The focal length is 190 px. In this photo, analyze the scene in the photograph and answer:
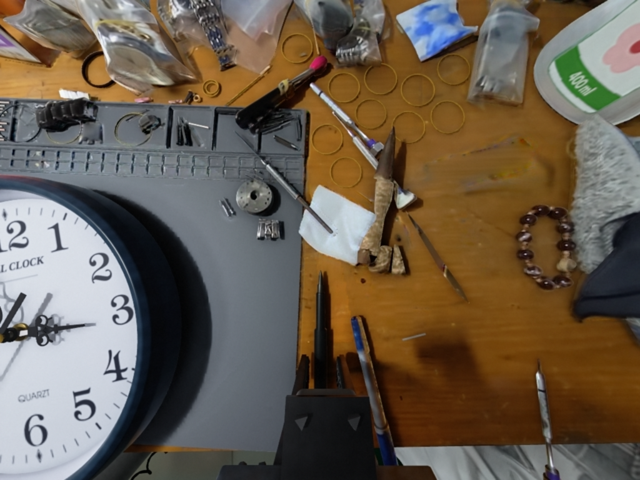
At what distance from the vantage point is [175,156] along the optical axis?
7.07 inches

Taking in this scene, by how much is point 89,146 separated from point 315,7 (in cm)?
24.2

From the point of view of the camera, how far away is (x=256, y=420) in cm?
16.7

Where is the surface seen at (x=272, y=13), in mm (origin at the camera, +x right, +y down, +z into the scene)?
(-46, -216, 180)

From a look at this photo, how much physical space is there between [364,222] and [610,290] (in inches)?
8.12

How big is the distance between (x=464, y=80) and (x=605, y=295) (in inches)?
8.83

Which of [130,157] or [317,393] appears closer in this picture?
[317,393]

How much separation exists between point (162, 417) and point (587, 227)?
40.0cm

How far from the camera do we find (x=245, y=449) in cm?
16.6

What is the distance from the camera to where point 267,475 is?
7.0 centimetres

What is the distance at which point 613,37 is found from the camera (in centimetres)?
13.7

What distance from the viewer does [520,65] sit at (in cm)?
17.1

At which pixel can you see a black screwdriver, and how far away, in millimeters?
(319, 371), 160 millimeters

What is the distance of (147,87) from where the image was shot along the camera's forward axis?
184 millimetres

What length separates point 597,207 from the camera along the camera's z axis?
152 millimetres

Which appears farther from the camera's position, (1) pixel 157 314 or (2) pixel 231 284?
(2) pixel 231 284

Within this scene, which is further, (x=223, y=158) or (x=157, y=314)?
(x=223, y=158)

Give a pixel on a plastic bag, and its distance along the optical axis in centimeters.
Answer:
(132, 60), 16.2 centimeters

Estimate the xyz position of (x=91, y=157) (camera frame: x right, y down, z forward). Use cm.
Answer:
(-22.0, -8.0, 18.2)
